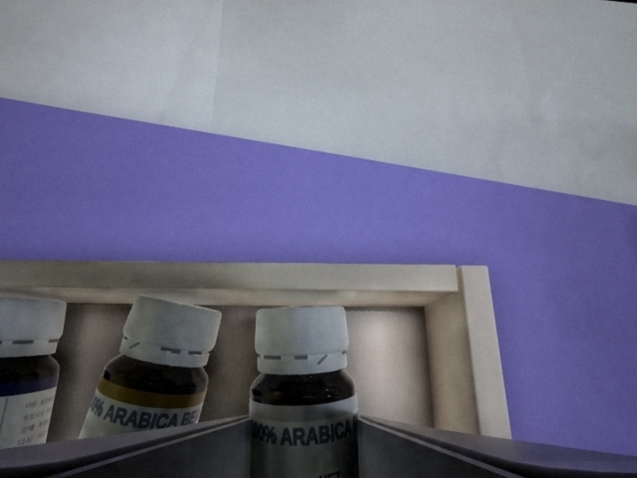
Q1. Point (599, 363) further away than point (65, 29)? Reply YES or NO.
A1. NO

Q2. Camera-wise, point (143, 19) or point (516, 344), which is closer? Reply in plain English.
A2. That would be point (516, 344).

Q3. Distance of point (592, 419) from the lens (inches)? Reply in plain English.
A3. The camera is 3.6 inches from point (592, 419).

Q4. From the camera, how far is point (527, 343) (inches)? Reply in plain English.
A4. Roughly 3.8 inches from the viewpoint.

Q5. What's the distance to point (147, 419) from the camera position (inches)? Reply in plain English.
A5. Approximately 2.6 inches.

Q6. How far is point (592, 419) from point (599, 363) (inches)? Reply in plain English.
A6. roughly 0.6 inches

